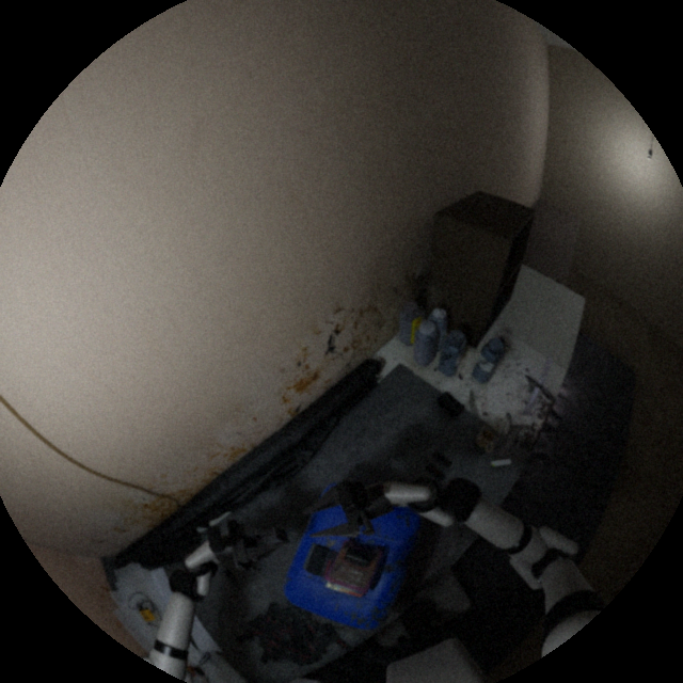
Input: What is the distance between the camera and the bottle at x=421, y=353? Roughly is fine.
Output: ~0.90 meters
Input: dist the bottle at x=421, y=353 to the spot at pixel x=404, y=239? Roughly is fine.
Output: ~0.40 meters
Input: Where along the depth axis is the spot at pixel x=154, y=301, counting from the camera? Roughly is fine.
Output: ~0.37 meters
